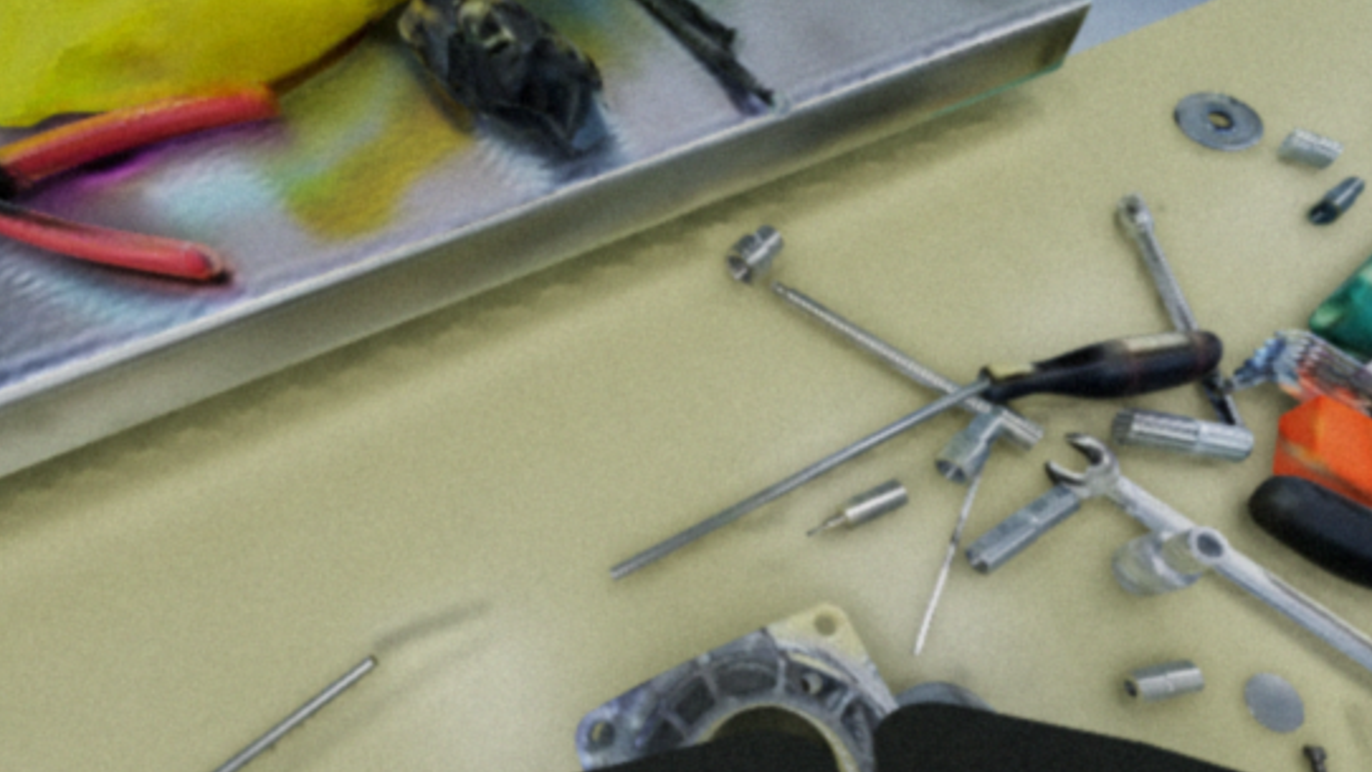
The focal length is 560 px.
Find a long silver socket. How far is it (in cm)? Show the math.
Location: (1044, 517)
Endpoints: (972, 564), (1073, 491)
Span in pixels = √((1073 - 972)² + (564 - 491)²) = 125 px
True span ≈ 5.1 cm
Depth = focal length · true span / span in pixels = 560 · 5.1 / 125 = 22.8 cm
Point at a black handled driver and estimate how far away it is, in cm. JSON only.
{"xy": [1274, 504], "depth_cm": 21.8}
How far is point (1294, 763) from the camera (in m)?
0.202
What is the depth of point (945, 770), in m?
0.089
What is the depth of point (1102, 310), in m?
0.281
